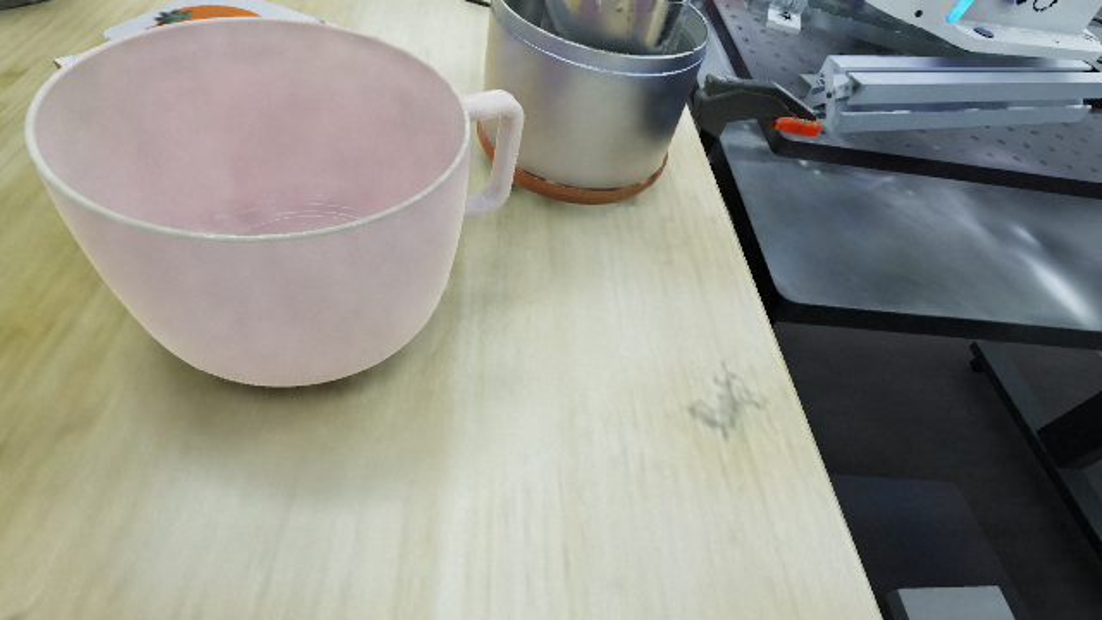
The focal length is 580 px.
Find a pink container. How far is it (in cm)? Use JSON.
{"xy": [266, 205], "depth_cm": 26.6}
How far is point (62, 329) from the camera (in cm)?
21.8
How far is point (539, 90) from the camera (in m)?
0.279
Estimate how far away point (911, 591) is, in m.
0.971
